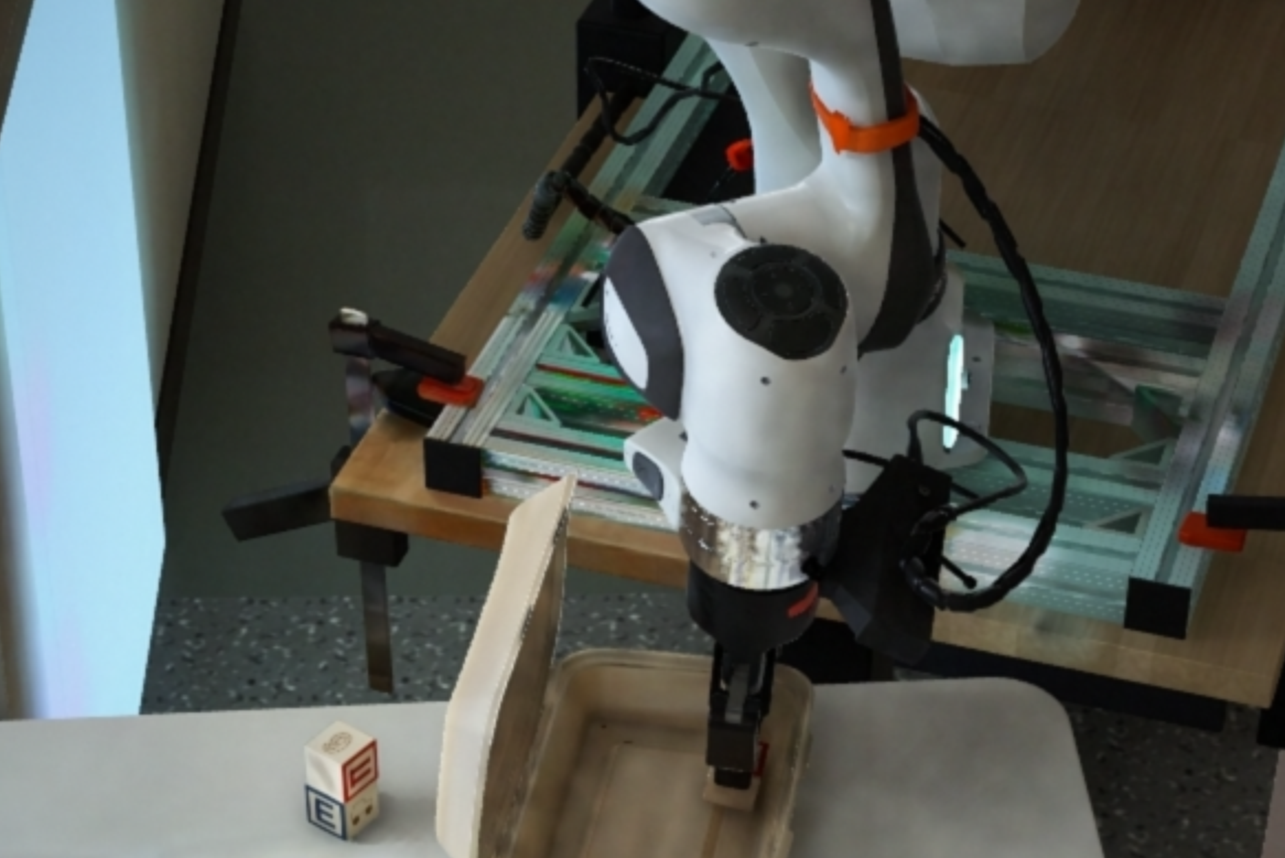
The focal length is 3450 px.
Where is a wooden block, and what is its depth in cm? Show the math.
Position in the image: (336, 764)
Opposite edges: (304, 743), (374, 778)
Size in pixels = √((374 − 304)² + (778 − 743)²) = 78 px
Actual size ≈ 4.7 cm
Distance = focal length × actual size ÷ size in pixels = 3450 × 4.7 ÷ 78 = 207.9 cm
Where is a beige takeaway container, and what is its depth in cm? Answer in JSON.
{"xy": [611, 839], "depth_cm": 199.2}
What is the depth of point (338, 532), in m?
2.309
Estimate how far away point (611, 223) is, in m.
2.225
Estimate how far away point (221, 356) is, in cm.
365.9
